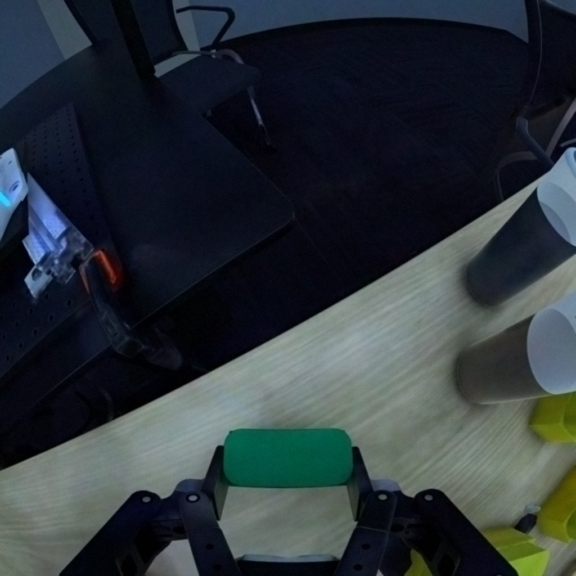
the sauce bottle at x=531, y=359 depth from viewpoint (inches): 4
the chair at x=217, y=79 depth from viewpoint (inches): 34
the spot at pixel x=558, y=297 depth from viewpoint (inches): 8
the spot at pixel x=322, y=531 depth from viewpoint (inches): 6
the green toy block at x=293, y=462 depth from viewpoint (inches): 5
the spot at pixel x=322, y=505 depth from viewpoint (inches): 6
